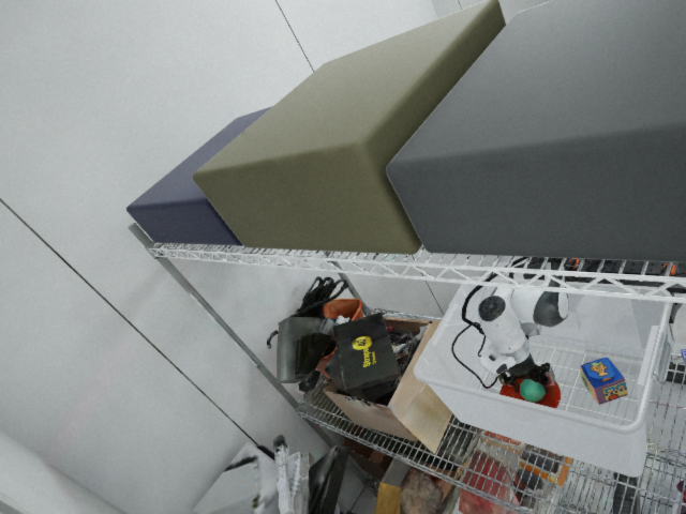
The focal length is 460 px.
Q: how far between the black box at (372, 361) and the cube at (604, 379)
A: 605 mm
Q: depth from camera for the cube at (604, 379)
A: 1172 mm
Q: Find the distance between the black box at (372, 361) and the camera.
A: 1370 mm
